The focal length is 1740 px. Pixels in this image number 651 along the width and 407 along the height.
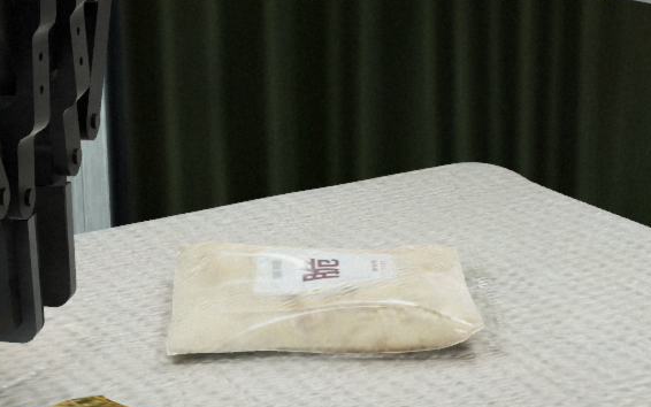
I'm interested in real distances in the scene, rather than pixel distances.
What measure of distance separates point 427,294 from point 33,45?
36.9cm

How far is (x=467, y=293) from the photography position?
0.823 meters

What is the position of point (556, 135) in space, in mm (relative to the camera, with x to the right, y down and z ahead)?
(176, -52, 1336)

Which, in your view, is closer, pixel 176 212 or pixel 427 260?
pixel 427 260

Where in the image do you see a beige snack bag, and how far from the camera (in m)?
(255, 279), 0.828 m

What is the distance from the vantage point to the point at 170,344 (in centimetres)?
79.3

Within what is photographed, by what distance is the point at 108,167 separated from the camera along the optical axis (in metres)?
1.251

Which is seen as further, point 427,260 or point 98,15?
point 427,260

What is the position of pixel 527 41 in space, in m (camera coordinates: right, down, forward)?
(0.151, -0.121, 1.306)

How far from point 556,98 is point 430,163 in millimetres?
108

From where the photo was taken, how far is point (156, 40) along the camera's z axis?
1.232 meters

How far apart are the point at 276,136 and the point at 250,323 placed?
49.4 centimetres

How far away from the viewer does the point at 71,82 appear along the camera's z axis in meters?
0.495

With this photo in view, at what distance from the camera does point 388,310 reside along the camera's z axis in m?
0.788

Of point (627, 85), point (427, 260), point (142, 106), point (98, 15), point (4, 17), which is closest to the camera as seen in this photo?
point (4, 17)

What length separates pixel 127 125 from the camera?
4.085 feet

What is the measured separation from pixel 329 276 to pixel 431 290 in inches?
2.00

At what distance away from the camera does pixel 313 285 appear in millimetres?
815
